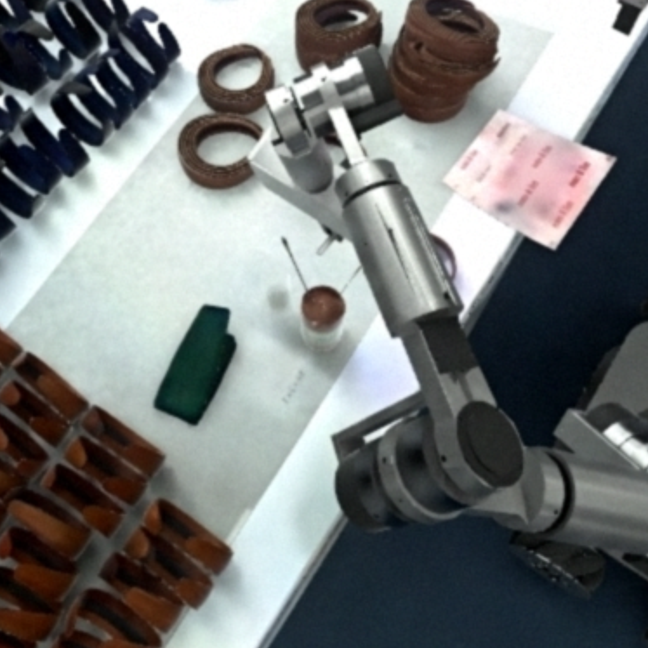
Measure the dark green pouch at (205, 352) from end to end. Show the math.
Actual size ≈ 18.5 cm
Edges: (173, 416), (228, 307)
Apparent size = √((228 − 173)² + (416 − 307)²) = 122 px
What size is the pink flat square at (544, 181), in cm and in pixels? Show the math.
Actual size ≈ 21.0 cm
Edges: (477, 136), (583, 207)
Apparent size = √((583 − 477)² + (207 − 136)²) = 128 px
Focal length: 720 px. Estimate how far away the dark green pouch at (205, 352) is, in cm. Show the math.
Depth = focal length × actual size / apparent size = 720 × 18.5 / 122 = 109.2 cm
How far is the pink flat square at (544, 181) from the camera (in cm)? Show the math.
Depth = focal length × actual size / apparent size = 720 × 21.0 / 128 = 118.1 cm
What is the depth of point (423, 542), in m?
1.650
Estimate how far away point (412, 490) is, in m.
0.466
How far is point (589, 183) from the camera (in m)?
1.183
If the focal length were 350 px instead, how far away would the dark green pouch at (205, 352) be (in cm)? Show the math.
Depth = focal length × actual size / apparent size = 350 × 18.5 / 122 = 53.1 cm
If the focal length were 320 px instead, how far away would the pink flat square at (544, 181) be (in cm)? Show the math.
Depth = focal length × actual size / apparent size = 320 × 21.0 / 128 = 52.5 cm
